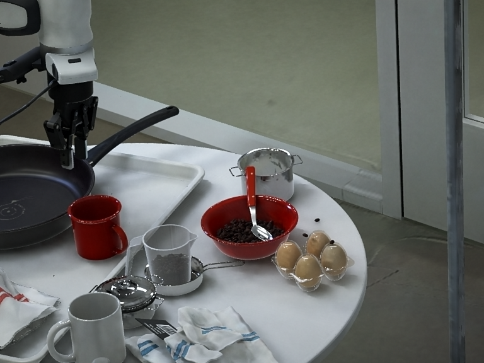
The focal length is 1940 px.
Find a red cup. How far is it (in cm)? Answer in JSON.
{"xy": [91, 230], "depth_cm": 323.9}
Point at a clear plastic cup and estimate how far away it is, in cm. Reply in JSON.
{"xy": [162, 263], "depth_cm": 315.3}
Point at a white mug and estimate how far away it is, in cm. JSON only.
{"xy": [87, 327], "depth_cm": 295.9}
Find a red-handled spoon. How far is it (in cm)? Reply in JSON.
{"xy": [251, 174], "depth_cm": 334.7}
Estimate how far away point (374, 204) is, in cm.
476.6
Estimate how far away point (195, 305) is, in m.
3.15
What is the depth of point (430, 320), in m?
4.36
